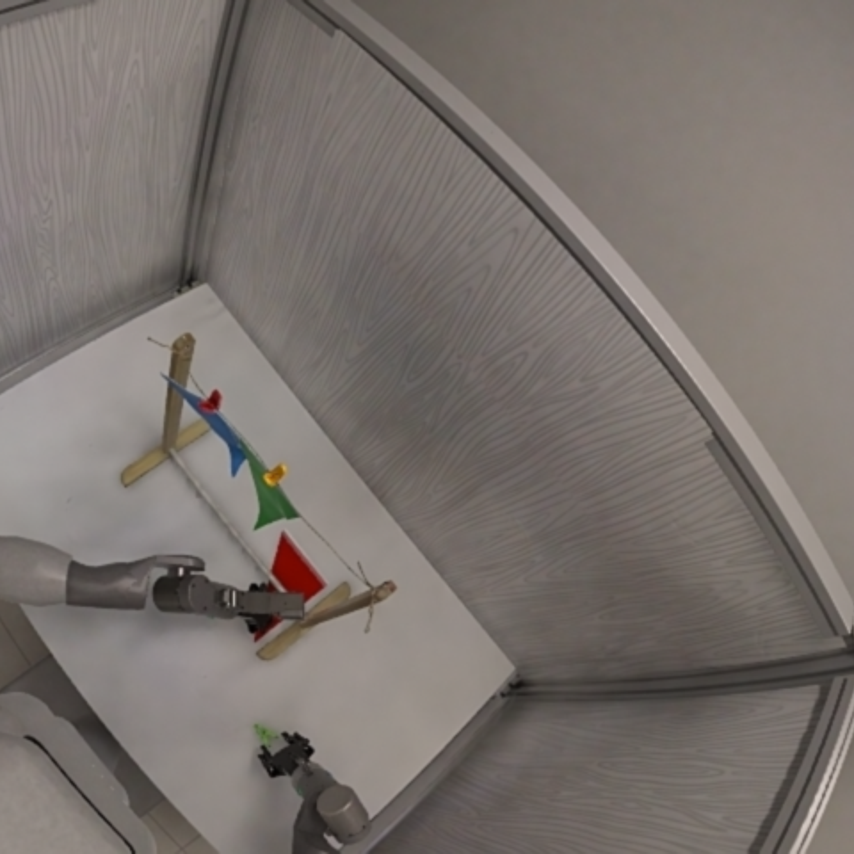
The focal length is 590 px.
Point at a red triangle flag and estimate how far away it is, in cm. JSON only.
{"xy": [292, 572], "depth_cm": 108.3}
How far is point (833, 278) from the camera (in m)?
1.263
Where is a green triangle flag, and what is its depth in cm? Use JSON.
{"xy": [278, 506], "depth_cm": 77.1}
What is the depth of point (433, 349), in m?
0.824
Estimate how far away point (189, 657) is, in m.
0.954
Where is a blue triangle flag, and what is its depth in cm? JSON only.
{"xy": [225, 433], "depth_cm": 78.6}
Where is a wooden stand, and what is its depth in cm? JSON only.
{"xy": [175, 443], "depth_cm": 106.1}
